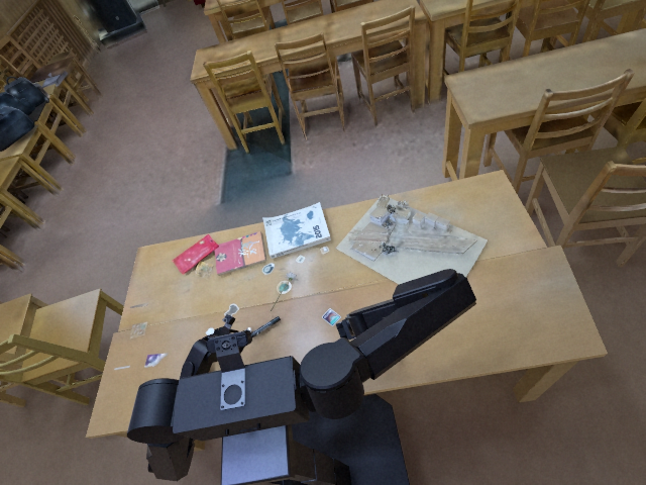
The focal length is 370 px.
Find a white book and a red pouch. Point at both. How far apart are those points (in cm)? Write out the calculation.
White book: at (314, 228), depth: about 164.0 cm
Red pouch: at (184, 263), depth: about 171.0 cm
Offset across the image: about 62.6 cm
Depth offset = 171.0 - 164.0 = 7.0 cm
Distance = sqrt(offset across the image^2 + depth offset^2) = sqrt(62.6^2 + 7.0^2) = 63.0 cm
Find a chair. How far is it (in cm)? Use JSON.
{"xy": [55, 356], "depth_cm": 170.2}
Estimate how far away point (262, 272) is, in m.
1.60
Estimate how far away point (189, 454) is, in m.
1.07
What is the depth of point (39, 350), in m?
1.62
